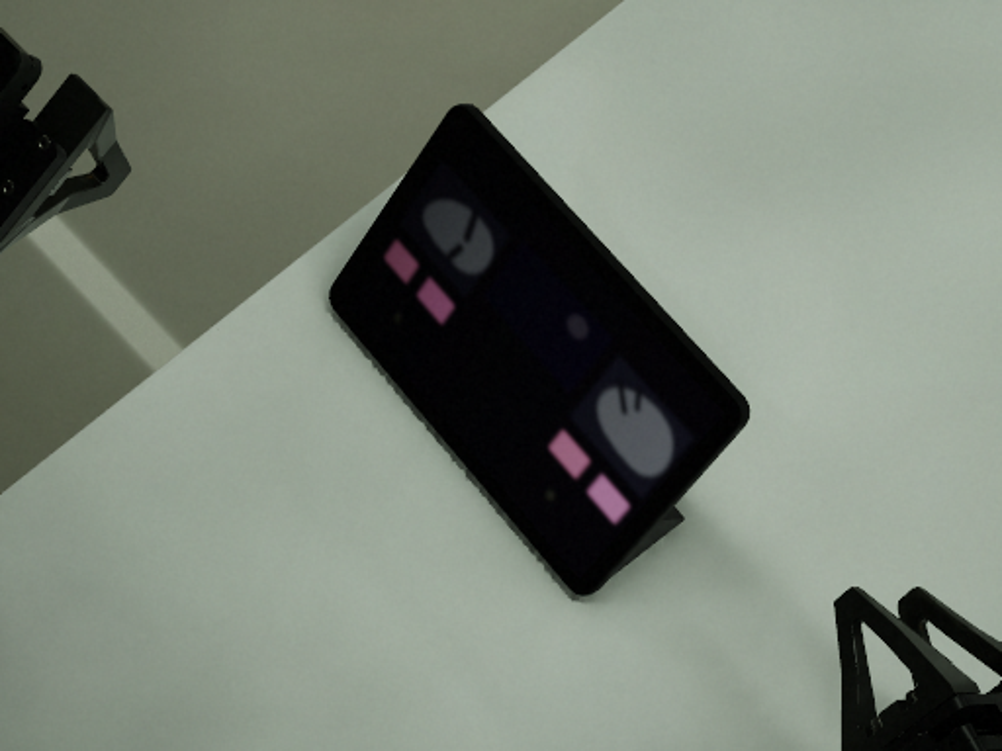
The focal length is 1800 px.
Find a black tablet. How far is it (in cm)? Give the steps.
Position in the image: (603, 374)
Endpoints: (387, 200), (682, 520)
Span in the image = √((682 − 387)² + (520 − 200)²) = 435 px
Physical span ≈ 23.3 cm
Depth = focal length × physical span / span in the image = 1800 × 23.3 / 435 = 96.4 cm
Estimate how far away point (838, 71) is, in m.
1.081
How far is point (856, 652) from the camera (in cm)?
80.4
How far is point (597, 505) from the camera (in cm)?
92.4
